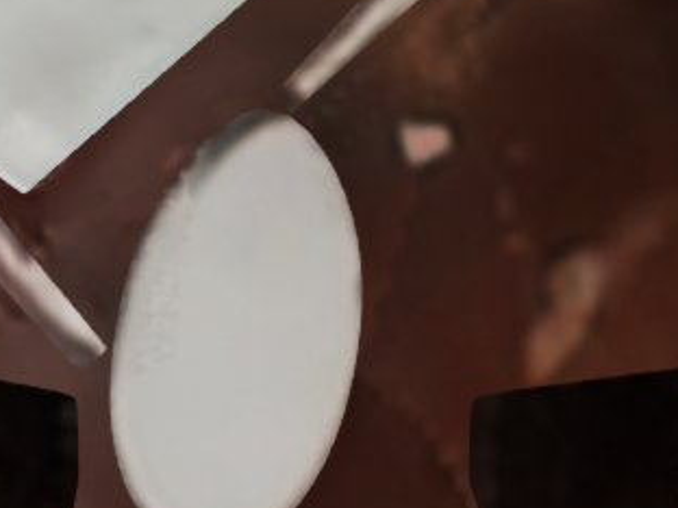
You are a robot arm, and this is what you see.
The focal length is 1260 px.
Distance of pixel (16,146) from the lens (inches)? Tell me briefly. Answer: Roughly 5.6 inches from the viewpoint.
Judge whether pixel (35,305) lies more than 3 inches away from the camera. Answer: yes
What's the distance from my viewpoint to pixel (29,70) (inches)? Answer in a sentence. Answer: Its depth is about 5.6 inches.
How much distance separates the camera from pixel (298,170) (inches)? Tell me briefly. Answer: Somewhere near 5.8 inches.
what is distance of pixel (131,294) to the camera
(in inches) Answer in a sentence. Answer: It's roughly 5.8 inches from the lens.
